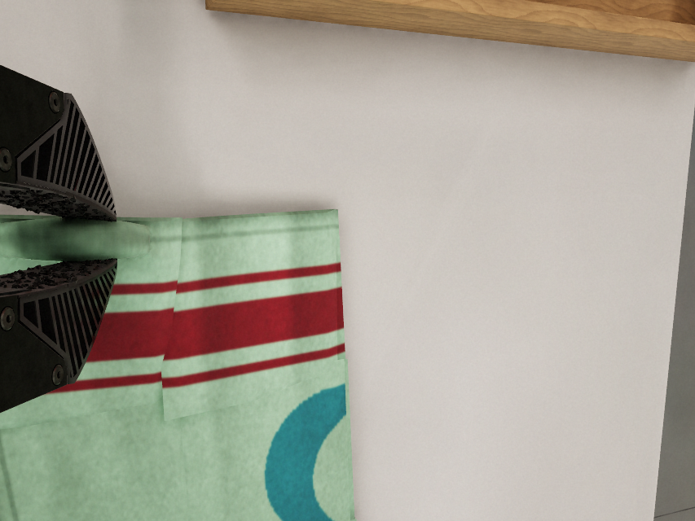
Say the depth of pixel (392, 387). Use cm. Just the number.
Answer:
30.6
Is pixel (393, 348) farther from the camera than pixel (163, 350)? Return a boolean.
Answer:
true
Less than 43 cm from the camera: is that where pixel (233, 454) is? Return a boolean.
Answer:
true
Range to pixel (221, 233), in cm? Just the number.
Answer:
24.2
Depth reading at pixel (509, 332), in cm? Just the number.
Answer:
33.6
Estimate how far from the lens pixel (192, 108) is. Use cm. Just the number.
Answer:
24.5
